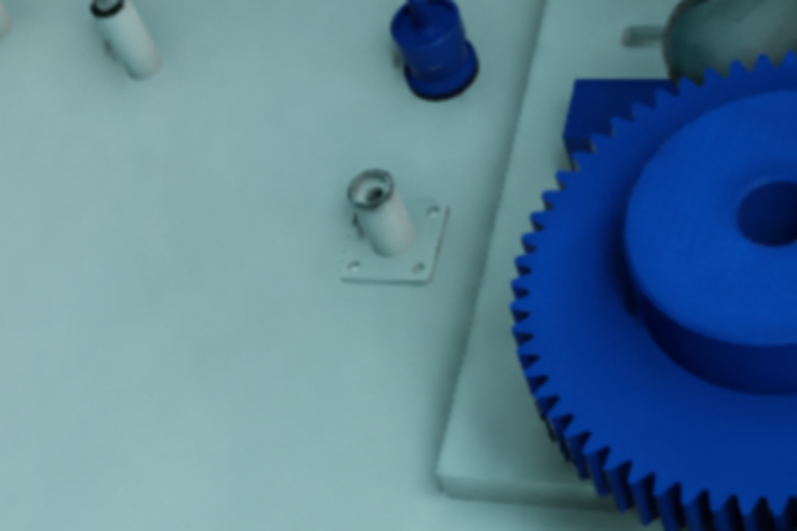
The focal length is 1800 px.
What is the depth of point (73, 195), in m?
0.36
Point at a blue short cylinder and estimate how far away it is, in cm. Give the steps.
Location: (416, 30)
Edges: (398, 54), (464, 32)
Apparent span = √((464 − 398)² + (54 − 32)²) = 70 px
Physical span ≈ 1.3 cm
Distance from the camera = focal length × physical span / apparent span = 1800 × 1.3 / 70 = 33.4 cm
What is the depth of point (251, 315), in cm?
33.0
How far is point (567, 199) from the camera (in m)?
0.21
